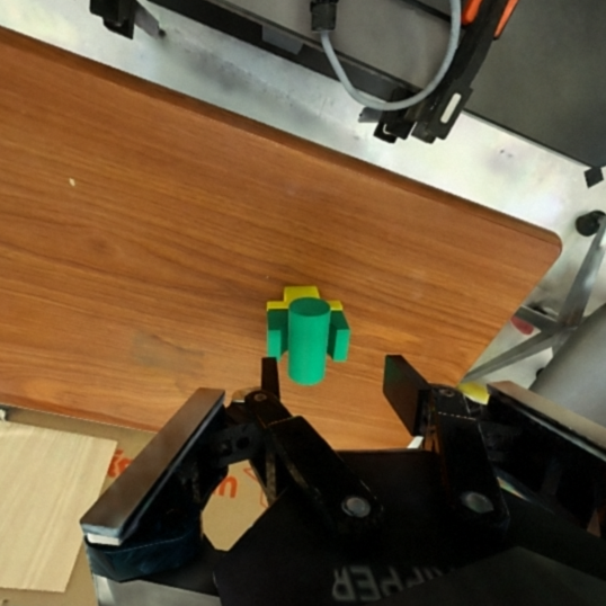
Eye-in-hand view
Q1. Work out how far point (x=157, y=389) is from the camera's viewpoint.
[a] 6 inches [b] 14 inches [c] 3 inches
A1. [b]

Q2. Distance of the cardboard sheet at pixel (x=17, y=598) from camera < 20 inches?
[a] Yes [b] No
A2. [a]

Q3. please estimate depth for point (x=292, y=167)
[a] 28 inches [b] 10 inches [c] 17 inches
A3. [b]

